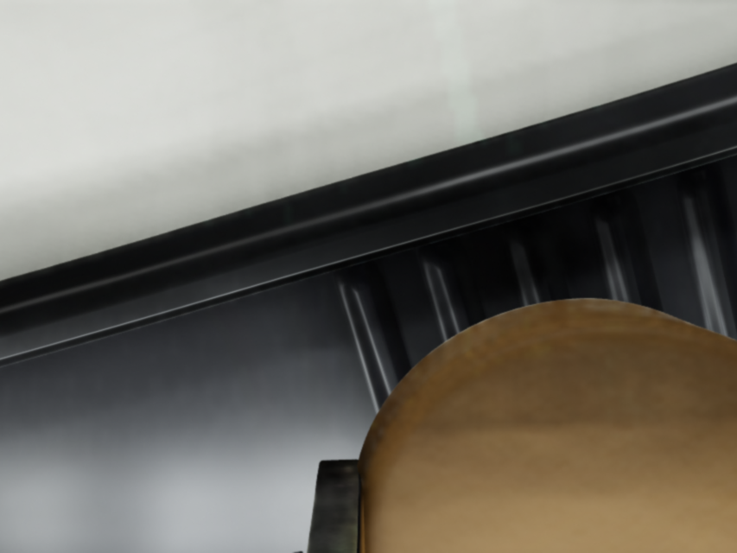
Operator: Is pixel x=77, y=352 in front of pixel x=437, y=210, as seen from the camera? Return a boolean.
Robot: False
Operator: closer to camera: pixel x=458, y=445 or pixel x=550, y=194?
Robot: Pixel x=458, y=445.
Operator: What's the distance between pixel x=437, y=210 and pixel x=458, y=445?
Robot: Approx. 4.3 centimetres.
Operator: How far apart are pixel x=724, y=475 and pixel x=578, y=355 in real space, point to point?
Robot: Approx. 2.9 centimetres.
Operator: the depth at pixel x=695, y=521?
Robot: Approx. 14.8 centimetres.
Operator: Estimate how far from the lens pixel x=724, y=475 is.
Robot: Approx. 14.7 centimetres.
